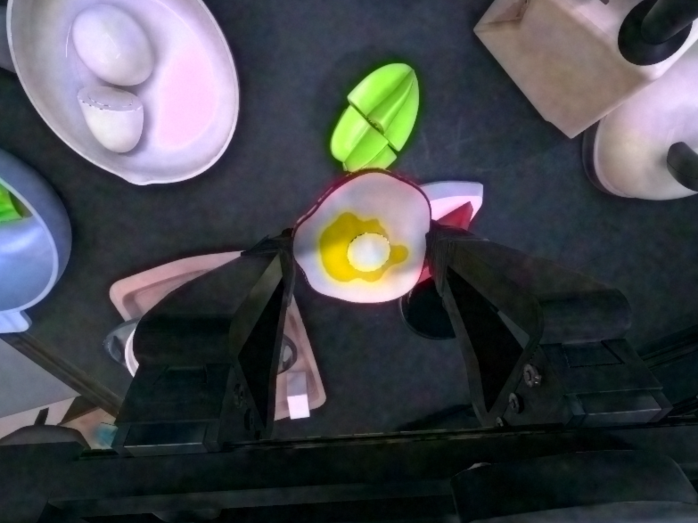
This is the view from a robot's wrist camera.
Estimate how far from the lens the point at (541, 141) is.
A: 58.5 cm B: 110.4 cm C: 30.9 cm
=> C
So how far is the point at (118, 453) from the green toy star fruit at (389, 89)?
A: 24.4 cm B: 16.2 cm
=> A
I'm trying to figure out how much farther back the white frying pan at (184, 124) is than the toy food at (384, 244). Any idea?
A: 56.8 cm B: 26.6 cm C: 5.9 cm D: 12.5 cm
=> D
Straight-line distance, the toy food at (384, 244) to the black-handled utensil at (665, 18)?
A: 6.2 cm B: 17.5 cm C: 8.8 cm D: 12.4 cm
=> D
